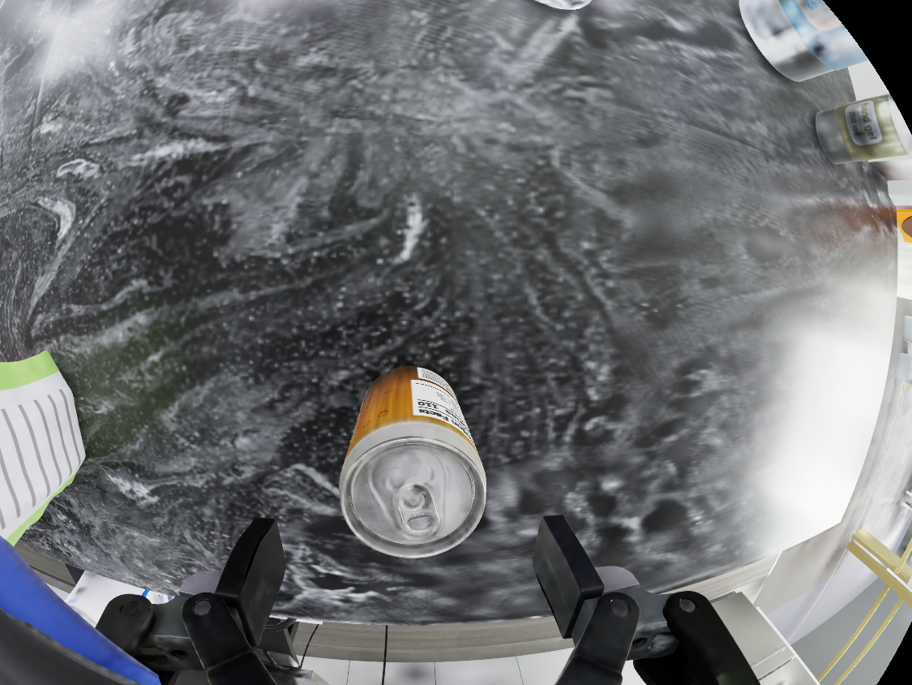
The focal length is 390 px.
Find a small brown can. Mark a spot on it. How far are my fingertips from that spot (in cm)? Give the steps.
Where the fingertips would meet: pixel (409, 527), depth ~ 13.3 cm
Small brown can: pixel (428, 461), depth ~ 13.9 cm
Ahead = object depth - fingertip depth = 13.9 - 13.3 = 0.6 cm
Right of the fingertips ~ 0.7 cm
Down from the fingertips ~ -2.3 cm
Total distance = sqrt(ahead**2 + right**2 + down**2) = sqrt(0.6**2 + 0.7**2 + (-2.3)**2) = 2.5 cm
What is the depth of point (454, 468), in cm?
13.9
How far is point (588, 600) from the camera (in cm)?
8.2
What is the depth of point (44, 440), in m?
0.20
